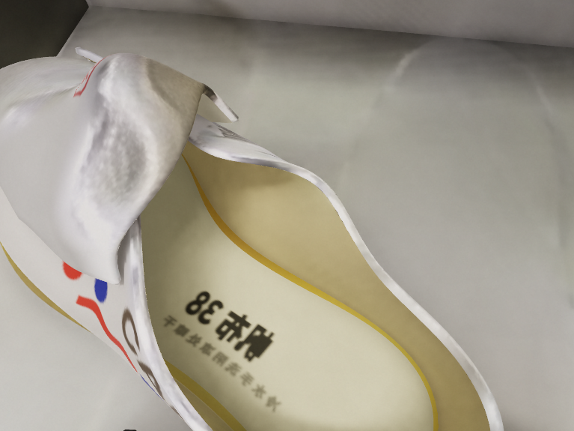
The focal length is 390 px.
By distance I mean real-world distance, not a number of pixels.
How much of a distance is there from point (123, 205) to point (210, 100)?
0.04 metres

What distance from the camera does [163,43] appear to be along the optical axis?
0.26m

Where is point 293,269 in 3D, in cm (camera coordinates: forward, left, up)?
(15.0, -0.3, -2.1)

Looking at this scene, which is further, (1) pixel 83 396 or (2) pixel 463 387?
(1) pixel 83 396

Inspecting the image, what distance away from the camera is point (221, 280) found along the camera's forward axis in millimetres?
154

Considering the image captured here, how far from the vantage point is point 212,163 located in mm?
163

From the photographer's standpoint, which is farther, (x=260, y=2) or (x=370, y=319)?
(x=260, y=2)

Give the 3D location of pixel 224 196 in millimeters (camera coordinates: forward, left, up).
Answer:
(163, 26, 8)

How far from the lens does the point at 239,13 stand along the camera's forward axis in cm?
27.1

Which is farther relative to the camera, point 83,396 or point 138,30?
point 138,30

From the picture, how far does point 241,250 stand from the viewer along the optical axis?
16.0 centimetres

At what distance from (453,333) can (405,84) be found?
5.90 inches

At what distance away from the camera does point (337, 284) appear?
0.423 ft

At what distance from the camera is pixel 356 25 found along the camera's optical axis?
26.2 centimetres

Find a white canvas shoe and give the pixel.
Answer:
(293, 378)

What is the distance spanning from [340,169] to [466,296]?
8.7cm

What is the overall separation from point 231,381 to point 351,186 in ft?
0.36

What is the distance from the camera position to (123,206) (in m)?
0.10
